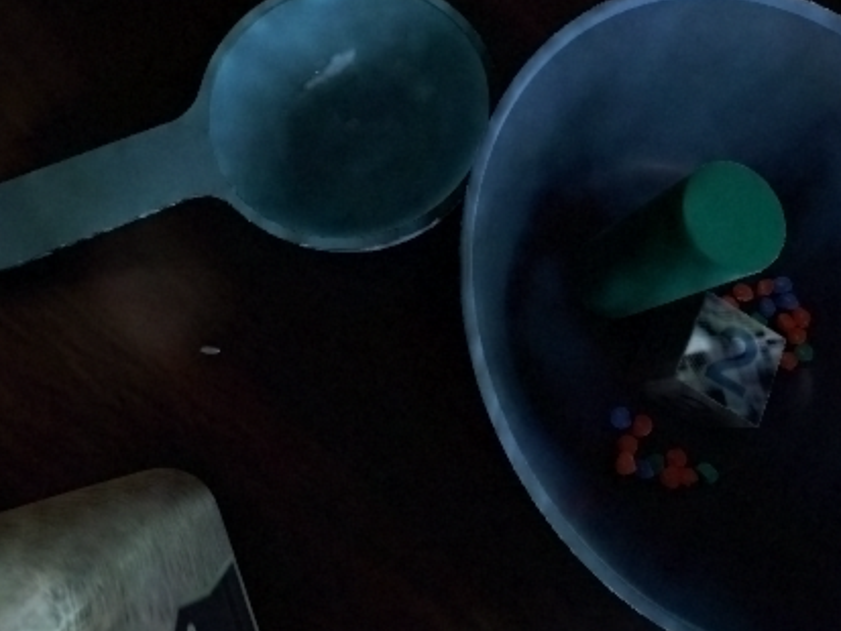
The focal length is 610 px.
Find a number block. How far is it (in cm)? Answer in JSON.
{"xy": [707, 347], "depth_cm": 17.9}
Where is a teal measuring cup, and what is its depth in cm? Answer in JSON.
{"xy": [355, 80], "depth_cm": 19.7}
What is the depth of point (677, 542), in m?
0.166
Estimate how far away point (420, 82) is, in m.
0.195
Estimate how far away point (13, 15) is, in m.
0.186
